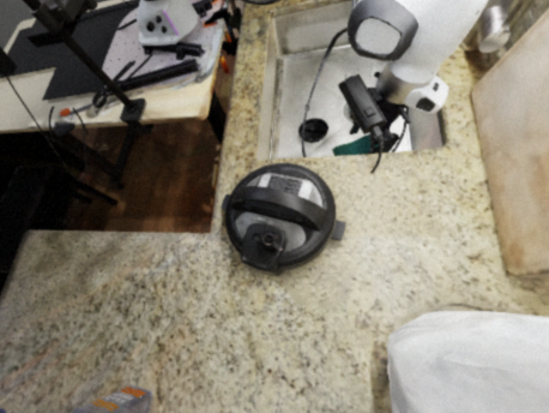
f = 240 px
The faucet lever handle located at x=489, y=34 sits fifty-one centimetres from the camera.
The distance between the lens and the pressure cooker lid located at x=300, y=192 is forty-seven centimetres.
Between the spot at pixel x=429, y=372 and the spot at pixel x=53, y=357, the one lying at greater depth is the spot at pixel x=53, y=357.
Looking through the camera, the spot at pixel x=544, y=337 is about twenty-four centimetres away.
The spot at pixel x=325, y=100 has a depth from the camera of eighty-one centimetres.
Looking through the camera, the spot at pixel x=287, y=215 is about forty-four centimetres away.
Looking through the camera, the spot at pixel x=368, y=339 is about forty centimetres away.
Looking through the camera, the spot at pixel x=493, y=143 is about forty-eight centimetres away.
